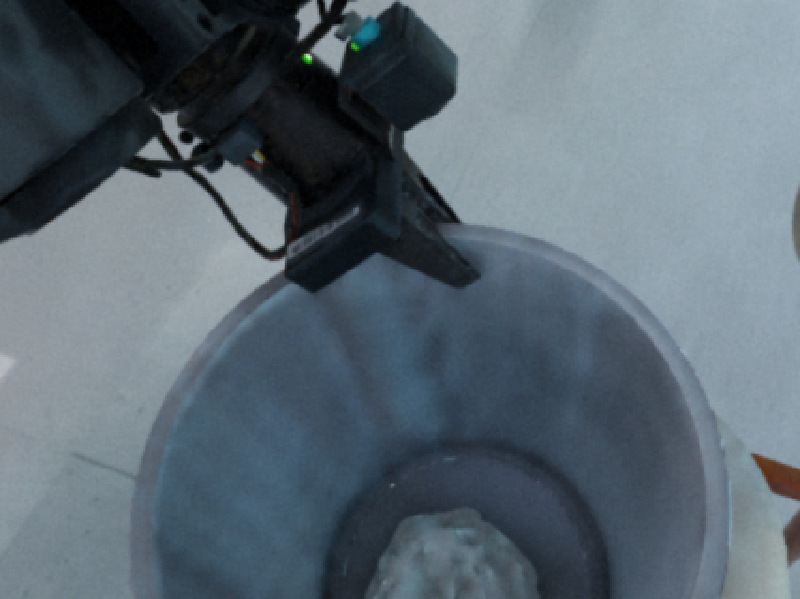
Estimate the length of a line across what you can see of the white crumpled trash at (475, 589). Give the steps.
Physical size ≈ 9.7 cm
Opposite edges: (366, 589), (537, 589)
Size in pixels = 537 - 366 = 171 px
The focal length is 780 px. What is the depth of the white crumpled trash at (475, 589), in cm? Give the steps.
Distance = focal length * physical size / size in pixels = 780 * 9.7 / 171 = 44.2 cm
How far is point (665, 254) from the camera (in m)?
1.210
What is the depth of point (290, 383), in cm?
39.2
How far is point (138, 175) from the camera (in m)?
1.325
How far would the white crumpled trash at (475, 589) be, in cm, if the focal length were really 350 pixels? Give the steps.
Distance = focal length * physical size / size in pixels = 350 * 9.7 / 171 = 19.9 cm
